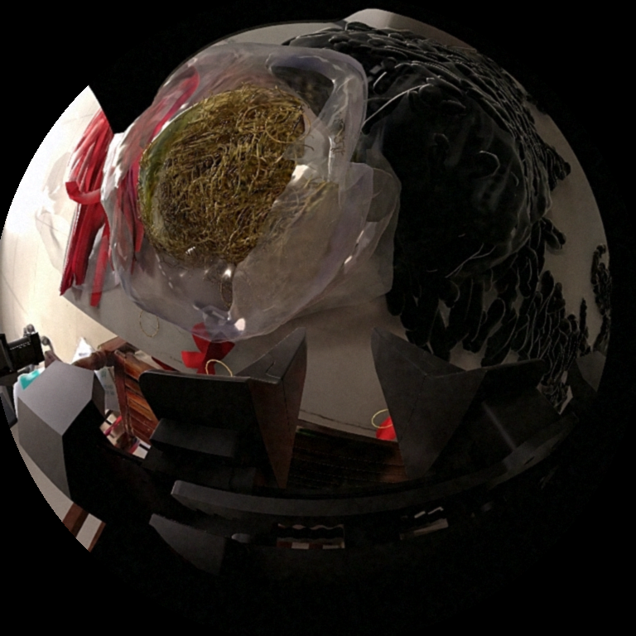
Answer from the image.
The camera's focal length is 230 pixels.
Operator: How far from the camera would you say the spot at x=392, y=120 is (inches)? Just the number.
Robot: 4.0
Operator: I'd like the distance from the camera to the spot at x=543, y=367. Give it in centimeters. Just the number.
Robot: 3.8
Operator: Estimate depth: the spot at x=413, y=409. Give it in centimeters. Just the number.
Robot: 6.7
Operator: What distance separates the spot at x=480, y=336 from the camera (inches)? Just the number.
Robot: 7.5
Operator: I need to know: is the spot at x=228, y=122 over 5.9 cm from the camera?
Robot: yes
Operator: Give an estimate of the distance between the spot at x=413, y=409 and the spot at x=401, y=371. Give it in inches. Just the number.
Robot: 0.6
